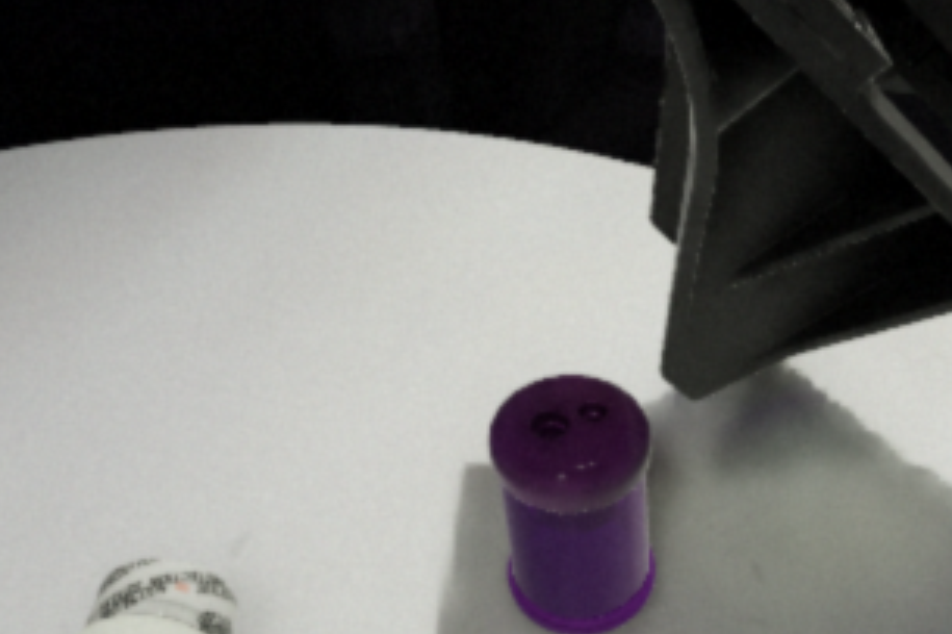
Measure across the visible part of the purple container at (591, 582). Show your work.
Real span ~ 4.3 cm
Edges: (506, 563), (651, 552)
Apparent span = sqrt((651 - 506)**2 + (563 - 552)**2) = 145 px
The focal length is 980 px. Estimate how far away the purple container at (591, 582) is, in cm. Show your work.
Depth = focal length * real span / apparent span = 980 * 4.3 / 145 = 29.1 cm
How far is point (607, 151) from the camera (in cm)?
201.5
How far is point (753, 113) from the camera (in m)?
0.18
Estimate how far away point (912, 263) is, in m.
0.20
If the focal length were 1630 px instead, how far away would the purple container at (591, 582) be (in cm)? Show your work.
Depth = focal length * real span / apparent span = 1630 * 4.3 / 145 = 48.3 cm
